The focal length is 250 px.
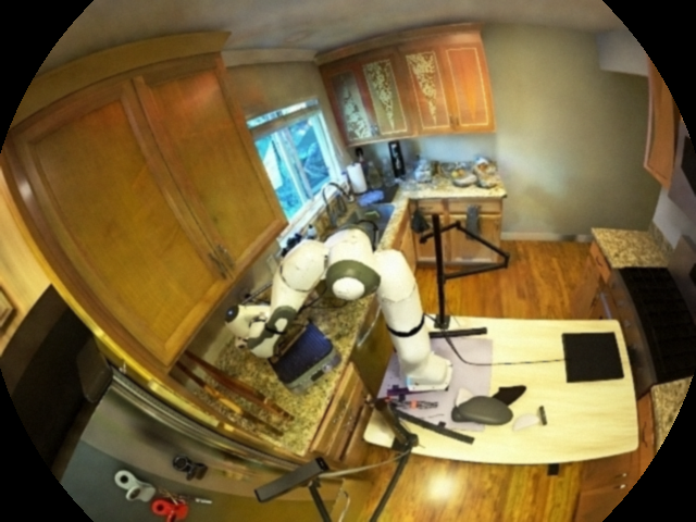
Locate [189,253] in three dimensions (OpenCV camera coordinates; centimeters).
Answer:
(-54.7, -2.4, 74.9)

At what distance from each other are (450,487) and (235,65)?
295.7 centimetres

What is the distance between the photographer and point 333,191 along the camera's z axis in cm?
222.1

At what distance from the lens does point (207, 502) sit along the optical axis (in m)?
0.27

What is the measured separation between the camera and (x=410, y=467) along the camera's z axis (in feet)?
4.03

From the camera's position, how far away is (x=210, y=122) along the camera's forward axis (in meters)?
0.76

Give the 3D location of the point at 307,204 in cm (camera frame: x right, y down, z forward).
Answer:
(-33.7, -46.3, 202.2)

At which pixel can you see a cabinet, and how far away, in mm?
(91,212), 424 mm

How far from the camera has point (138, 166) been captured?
543mm

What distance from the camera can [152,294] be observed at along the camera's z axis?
61.9 cm

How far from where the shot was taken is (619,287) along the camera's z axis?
0.80 m

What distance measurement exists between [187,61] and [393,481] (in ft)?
4.76

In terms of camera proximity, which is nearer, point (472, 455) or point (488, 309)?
point (472, 455)

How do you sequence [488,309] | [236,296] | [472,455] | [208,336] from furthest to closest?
1. [488,309]
2. [236,296]
3. [208,336]
4. [472,455]

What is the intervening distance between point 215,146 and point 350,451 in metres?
1.65

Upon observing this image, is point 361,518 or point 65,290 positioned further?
point 361,518

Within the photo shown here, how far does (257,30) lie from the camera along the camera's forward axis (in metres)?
0.85

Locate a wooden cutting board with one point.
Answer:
[210, 369]

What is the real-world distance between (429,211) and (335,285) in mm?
1924
